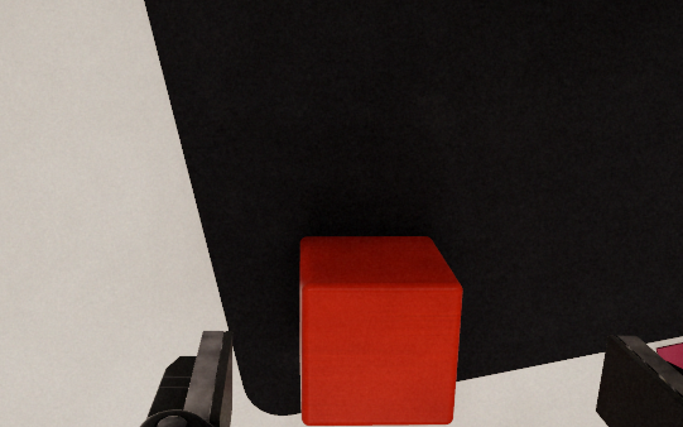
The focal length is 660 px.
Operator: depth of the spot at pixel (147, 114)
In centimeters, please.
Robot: About 22.9 cm
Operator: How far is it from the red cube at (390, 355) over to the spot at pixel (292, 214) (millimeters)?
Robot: About 66 mm
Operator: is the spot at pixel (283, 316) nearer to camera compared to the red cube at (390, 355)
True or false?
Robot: False
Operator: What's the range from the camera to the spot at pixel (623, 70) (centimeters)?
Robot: About 23.6 cm
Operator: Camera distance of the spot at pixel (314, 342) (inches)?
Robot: About 8.0 in
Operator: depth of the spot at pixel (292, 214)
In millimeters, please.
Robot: About 242 mm
